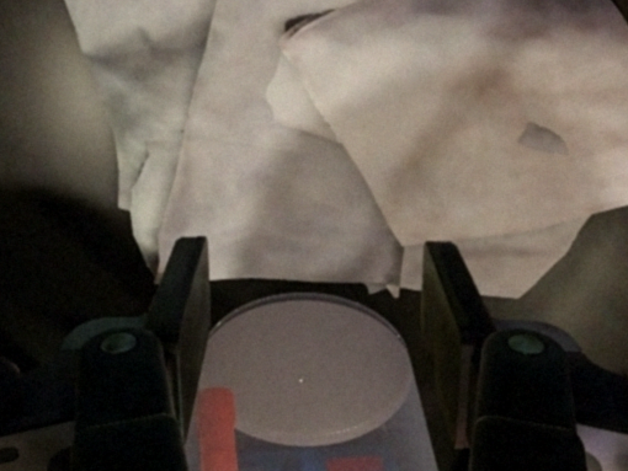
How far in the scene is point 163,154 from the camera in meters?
0.40

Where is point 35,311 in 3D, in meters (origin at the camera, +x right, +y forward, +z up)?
(-0.197, 0.502, -0.052)

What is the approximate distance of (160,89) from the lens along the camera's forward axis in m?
0.37

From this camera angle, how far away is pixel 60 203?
446 mm

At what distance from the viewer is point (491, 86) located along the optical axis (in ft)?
1.17

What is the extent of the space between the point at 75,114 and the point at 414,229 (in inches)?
8.45

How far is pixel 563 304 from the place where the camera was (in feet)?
1.72

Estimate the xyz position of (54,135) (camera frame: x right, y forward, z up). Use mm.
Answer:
(-156, 415, 61)

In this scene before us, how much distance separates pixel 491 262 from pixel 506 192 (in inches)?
2.79

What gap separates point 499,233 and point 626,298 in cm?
16.8

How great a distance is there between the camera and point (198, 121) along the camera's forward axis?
38.8 centimetres

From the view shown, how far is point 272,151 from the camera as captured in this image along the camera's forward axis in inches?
16.49

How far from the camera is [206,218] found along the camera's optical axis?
43.2 centimetres

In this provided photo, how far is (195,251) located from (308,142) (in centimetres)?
28.8

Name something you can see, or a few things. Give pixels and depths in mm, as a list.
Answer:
- white napkin [515,52]: 349 mm
